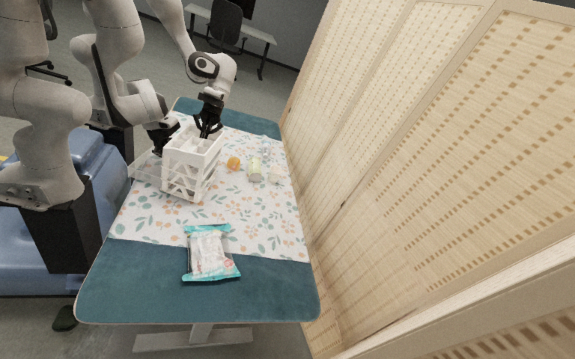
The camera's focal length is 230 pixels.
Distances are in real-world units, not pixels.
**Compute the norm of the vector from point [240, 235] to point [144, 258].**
~0.327 metres

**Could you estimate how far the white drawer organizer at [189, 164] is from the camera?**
Depth: 0.849 metres.

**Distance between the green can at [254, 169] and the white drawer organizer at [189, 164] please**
0.373 metres

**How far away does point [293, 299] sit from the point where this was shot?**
Looks like 0.809 metres.

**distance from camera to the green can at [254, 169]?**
The camera is 1.170 metres from the green can at [254, 169].

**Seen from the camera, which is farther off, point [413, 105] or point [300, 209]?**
It's point [300, 209].

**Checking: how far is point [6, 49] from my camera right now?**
Point [6, 49] sits about 0.495 metres away.

